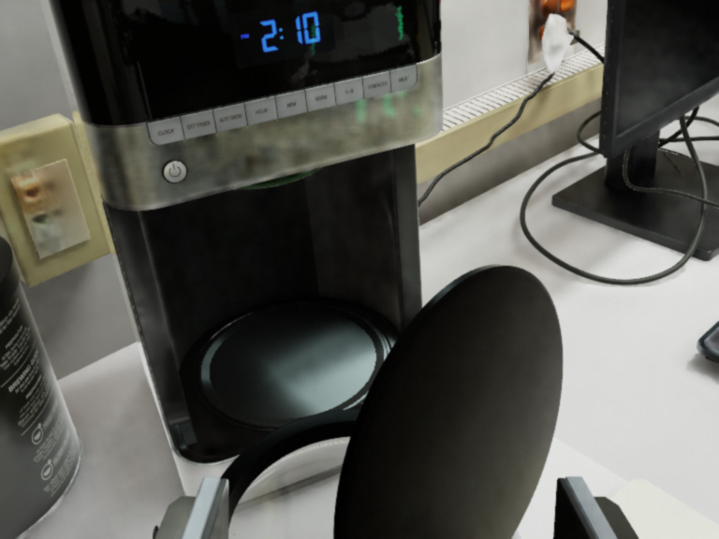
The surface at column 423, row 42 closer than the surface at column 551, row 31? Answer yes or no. yes
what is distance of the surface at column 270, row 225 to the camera 60.4cm
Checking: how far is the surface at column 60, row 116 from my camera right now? 61.2cm
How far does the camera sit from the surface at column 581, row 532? 17.4cm
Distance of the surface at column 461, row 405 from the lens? 22.4cm
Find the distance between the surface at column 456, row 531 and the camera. 23.9cm
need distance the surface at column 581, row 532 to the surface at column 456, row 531 7.2cm
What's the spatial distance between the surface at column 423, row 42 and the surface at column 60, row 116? 33.9cm
